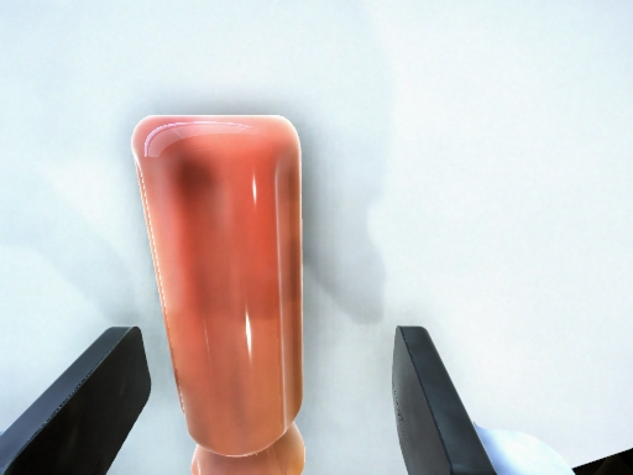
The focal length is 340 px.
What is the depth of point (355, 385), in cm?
10.3
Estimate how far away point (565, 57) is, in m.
0.073
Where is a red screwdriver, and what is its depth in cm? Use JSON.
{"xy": [220, 301], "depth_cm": 6.0}
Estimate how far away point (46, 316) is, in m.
0.095
